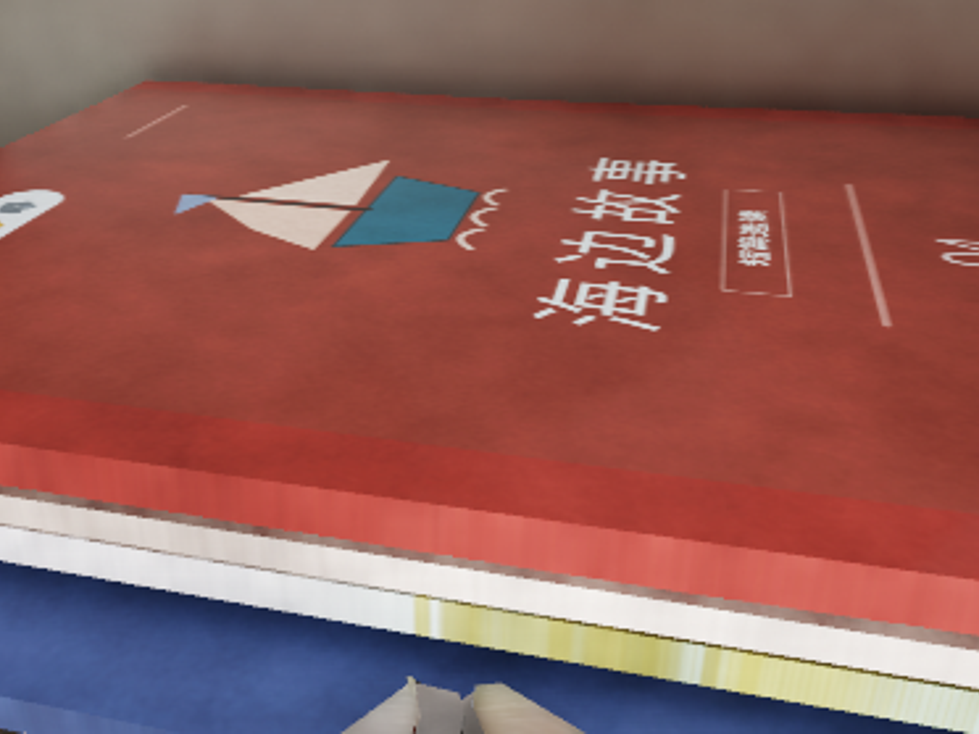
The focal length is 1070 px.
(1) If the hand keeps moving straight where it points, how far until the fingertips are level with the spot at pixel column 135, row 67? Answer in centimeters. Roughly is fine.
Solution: 21cm along the approach axis.
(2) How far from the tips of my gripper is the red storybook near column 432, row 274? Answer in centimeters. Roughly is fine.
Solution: roughly 8cm
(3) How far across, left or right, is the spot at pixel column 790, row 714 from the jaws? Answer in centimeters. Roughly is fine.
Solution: Close to 4cm right.
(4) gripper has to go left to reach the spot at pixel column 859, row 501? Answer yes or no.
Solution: No
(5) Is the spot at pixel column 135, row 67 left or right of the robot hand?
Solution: For the spot at pixel column 135, row 67, it's left.
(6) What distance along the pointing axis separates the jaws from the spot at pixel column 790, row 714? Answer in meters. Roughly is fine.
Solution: Looks like 0.01m.
